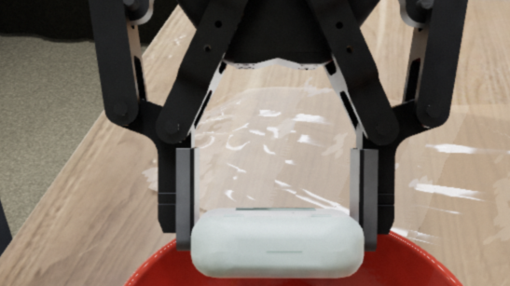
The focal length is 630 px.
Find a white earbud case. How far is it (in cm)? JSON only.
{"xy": [290, 244], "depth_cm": 20.4}
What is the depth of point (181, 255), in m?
0.31
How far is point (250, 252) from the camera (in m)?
0.20
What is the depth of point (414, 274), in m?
0.30
